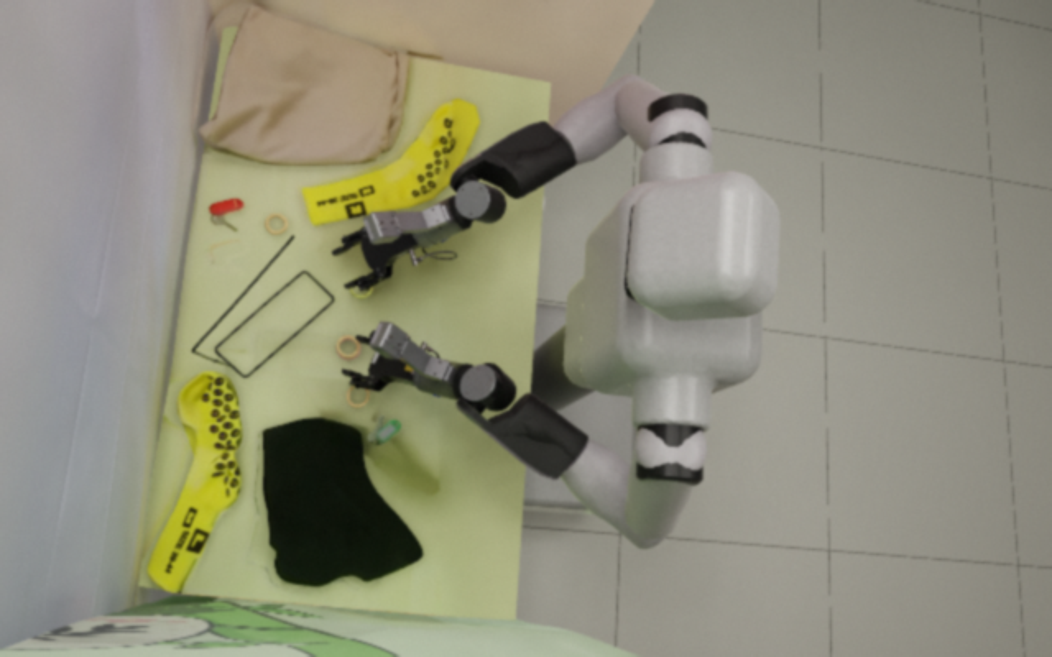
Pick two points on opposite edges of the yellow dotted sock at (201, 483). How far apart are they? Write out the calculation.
True span ≈ 34.2 cm
Edge pixels: (183, 591), (220, 373)
Apparent span = √((220 - 183)² + (591 - 373)²) = 221 px
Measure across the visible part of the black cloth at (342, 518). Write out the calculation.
True span ≈ 25.7 cm
Edge pixels: (329, 418), (350, 576)
Apparent span = √((350 - 329)² + (576 - 418)²) = 159 px
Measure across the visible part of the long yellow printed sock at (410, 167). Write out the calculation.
True span ≈ 35.5 cm
Edge pixels: (315, 225), (478, 127)
Apparent span = √((478 - 315)² + (225 - 127)²) = 190 px
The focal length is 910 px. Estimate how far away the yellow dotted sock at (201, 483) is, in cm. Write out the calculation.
Distance from the camera = focal length × true span / apparent span = 910 × 34.2 / 221 = 140.8 cm
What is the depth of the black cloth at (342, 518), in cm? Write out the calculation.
Distance from the camera = focal length × true span / apparent span = 910 × 25.7 / 159 = 147.1 cm
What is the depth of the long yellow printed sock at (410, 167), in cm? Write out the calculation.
Distance from the camera = focal length × true span / apparent span = 910 × 35.5 / 190 = 170.0 cm
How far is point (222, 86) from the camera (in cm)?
153.7
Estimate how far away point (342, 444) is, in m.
1.501
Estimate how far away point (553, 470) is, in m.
1.361
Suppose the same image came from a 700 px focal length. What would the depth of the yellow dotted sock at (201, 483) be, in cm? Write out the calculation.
Distance from the camera = focal length × true span / apparent span = 700 × 34.2 / 221 = 108.3 cm
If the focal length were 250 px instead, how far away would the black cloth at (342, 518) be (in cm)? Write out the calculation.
Distance from the camera = focal length × true span / apparent span = 250 × 25.7 / 159 = 40.4 cm
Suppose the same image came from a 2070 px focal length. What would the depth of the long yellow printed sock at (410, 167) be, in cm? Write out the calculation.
Distance from the camera = focal length × true span / apparent span = 2070 × 35.5 / 190 = 386.8 cm
